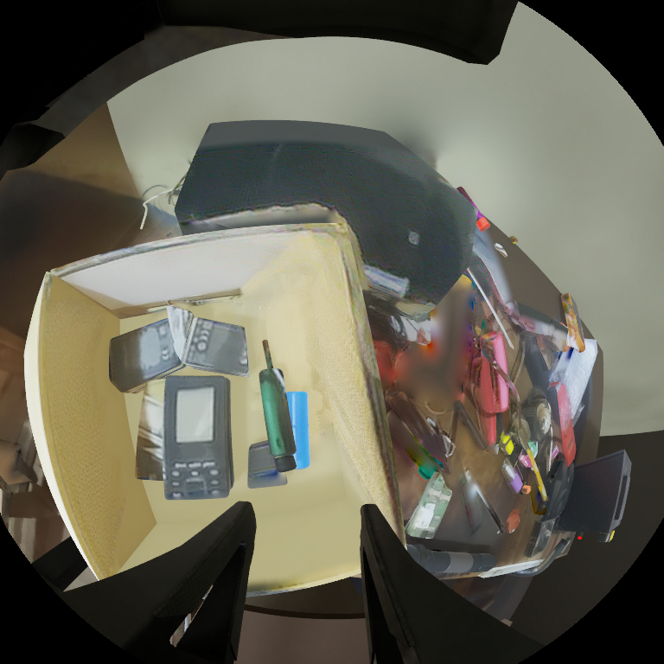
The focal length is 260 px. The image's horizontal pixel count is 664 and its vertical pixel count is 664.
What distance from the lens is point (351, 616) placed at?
1.291ft

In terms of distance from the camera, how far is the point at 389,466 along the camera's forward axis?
0.121 meters

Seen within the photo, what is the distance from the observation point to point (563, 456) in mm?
304

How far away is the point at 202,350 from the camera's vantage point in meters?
0.173

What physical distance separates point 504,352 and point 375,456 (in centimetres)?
24.1

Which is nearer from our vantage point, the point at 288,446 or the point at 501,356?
the point at 288,446

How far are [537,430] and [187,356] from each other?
1.463ft

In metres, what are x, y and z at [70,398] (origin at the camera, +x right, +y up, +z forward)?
(-0.163, -0.041, 0.101)

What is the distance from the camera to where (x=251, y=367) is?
0.702 feet

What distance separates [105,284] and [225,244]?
0.312 feet

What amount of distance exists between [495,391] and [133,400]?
0.384m

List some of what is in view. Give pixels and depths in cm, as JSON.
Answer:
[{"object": "green circuit board", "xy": [426, 516], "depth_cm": 21.7}, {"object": "dark grey handheld gadget", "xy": [202, 478], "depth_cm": 15.0}]

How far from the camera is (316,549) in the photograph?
0.128 metres

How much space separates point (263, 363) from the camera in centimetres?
21.8

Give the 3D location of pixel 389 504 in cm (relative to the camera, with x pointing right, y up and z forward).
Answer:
(3.2, -9.7, 12.3)

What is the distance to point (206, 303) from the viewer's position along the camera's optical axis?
0.704 feet

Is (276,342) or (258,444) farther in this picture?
(276,342)

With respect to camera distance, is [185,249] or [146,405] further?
[146,405]
